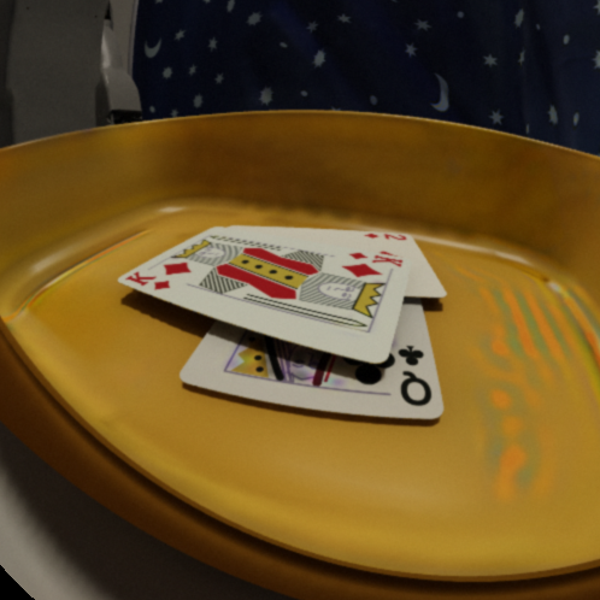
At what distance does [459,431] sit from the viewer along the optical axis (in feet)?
0.17

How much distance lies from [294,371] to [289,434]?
0.59 inches

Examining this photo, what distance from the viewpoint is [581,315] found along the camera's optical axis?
2.98 inches

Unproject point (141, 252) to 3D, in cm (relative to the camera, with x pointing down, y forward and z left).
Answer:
(-2.0, 12.6, 7.3)

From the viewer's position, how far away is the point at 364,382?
6.3 cm

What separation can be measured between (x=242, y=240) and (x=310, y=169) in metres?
0.06

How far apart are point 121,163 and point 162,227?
0.155ft

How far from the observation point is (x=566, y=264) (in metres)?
0.10

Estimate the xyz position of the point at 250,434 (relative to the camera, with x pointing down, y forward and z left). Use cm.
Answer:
(2.6, 5.4, 1.0)

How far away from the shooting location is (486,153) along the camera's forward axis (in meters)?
0.11

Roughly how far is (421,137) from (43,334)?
172mm

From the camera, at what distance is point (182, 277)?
0.09 m

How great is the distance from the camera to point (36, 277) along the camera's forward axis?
0.336 feet

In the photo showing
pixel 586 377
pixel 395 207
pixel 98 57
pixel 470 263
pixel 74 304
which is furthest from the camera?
pixel 98 57

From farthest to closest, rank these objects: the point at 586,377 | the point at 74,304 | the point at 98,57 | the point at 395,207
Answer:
1. the point at 98,57
2. the point at 395,207
3. the point at 74,304
4. the point at 586,377

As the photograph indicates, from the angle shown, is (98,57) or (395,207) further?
(98,57)

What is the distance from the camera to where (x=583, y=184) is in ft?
0.27

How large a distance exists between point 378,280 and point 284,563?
0.08 meters

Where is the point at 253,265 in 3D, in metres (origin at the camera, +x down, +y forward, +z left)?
(-0.011, 0.098, 0.015)

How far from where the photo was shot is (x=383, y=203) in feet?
0.47

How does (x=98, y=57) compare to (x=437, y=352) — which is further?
(x=98, y=57)

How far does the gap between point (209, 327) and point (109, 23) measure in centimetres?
85.2

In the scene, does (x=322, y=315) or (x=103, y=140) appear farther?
(x=103, y=140)
